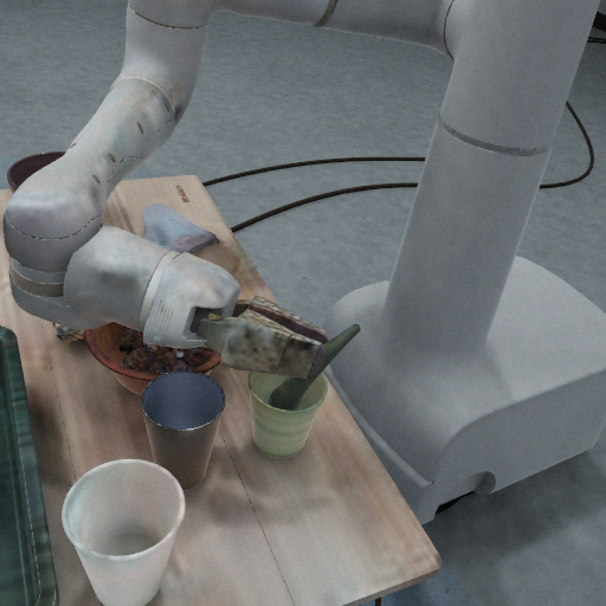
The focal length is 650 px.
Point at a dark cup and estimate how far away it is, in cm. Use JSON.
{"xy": [178, 438], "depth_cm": 57.3}
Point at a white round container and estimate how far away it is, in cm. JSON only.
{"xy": [115, 530], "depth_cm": 56.2}
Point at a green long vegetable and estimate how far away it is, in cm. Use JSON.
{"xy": [289, 397], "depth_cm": 62.9}
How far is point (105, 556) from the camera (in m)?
0.463
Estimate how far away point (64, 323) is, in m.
0.622
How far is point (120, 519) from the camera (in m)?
0.558
